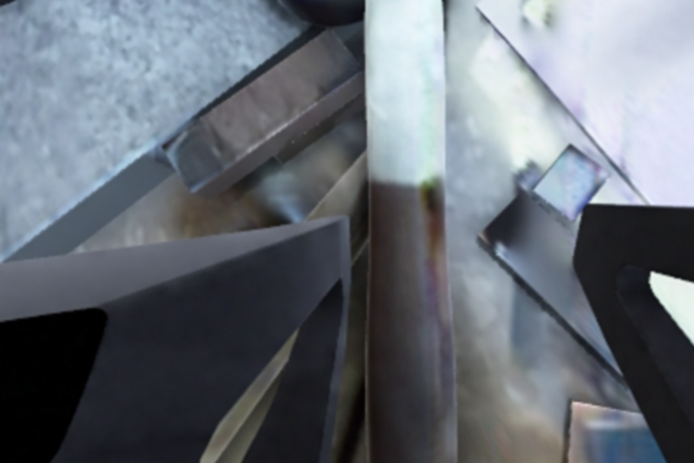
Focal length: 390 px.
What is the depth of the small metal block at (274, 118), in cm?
13.5
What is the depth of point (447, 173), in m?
0.158
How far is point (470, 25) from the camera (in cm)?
16.8
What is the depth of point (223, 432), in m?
0.129
